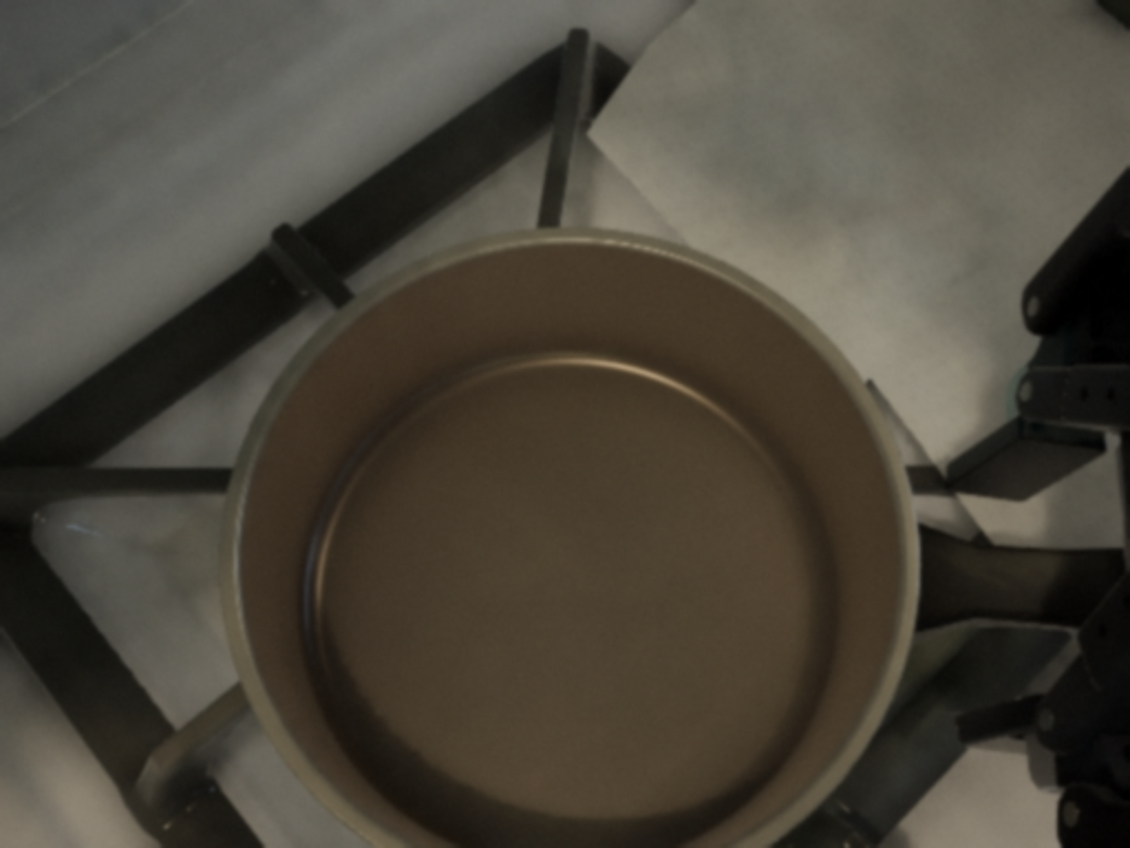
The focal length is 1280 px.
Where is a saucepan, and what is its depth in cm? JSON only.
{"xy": [614, 581], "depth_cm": 34.2}
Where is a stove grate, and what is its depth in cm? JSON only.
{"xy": [444, 168], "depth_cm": 41.9}
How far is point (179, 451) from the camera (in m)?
0.402
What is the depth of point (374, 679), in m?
0.332
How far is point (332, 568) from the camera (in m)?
0.343
